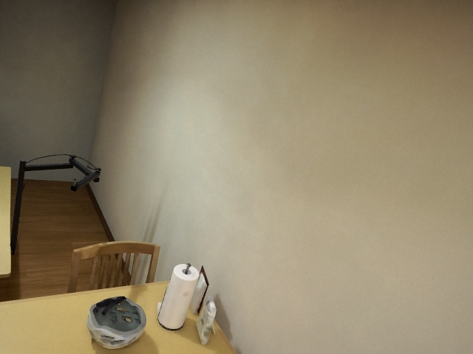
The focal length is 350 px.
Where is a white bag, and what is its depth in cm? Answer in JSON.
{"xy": [205, 313], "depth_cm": 159.5}
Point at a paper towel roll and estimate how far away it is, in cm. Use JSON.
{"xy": [182, 295], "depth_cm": 155.8}
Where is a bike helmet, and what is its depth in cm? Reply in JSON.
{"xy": [106, 331], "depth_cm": 135.1}
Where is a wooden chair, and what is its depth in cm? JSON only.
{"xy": [154, 252], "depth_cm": 204.0}
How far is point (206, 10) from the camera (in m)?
2.194
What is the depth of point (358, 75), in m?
1.258
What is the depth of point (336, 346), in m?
1.254
